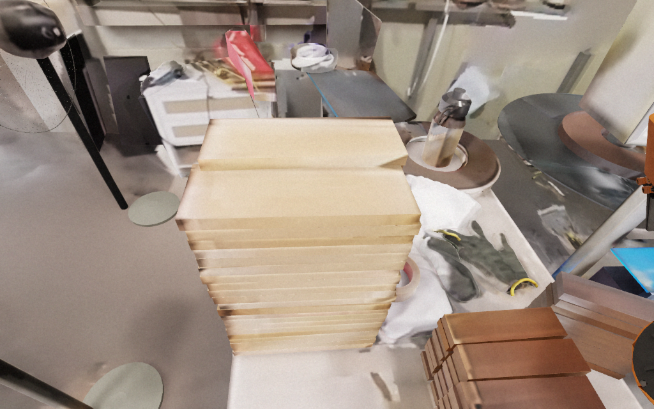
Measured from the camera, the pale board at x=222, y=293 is 42.1 cm away.
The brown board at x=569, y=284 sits 50.7 cm from the camera.
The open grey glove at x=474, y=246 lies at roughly 76.0 cm from the camera.
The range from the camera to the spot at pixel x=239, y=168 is 37.6 cm.
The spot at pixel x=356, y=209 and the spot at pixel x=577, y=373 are 40.1 cm apart.
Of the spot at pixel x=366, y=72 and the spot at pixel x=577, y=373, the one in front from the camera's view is the spot at pixel x=577, y=373.
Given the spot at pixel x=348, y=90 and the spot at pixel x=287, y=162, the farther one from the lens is the spot at pixel x=348, y=90.
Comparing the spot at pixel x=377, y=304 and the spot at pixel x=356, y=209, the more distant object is the spot at pixel x=377, y=304.
